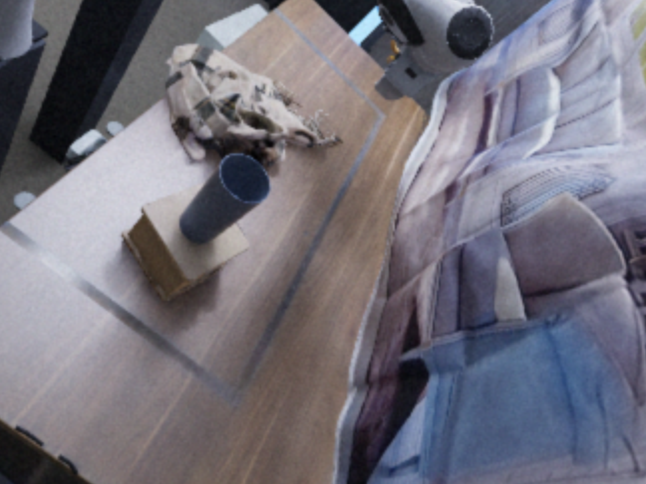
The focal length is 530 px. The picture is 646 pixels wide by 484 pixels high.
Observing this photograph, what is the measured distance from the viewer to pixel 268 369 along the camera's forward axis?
1.014m

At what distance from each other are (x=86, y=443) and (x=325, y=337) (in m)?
0.504

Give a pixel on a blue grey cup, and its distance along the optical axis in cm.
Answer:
[250, 186], 85.3 cm

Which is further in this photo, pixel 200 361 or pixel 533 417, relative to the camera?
pixel 200 361

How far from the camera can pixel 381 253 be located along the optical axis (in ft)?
4.448

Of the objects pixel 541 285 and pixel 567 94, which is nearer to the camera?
pixel 541 285

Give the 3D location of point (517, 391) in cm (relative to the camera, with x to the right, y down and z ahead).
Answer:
(26.8, 20.4, 75.1)

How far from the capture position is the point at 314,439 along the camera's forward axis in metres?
1.012

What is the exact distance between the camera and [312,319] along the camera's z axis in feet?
3.701

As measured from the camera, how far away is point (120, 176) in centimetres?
99.1

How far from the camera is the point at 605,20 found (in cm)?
132.7

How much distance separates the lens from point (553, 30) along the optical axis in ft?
5.040

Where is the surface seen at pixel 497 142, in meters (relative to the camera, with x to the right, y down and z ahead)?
(0.460, -0.267, 1.386)

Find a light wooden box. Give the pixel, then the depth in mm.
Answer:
[166,243], 863 mm

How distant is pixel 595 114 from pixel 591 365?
2.215 feet

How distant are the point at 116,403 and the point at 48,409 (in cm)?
9.6

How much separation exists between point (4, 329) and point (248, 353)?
0.406 m

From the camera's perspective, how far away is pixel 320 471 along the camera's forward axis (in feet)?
3.257
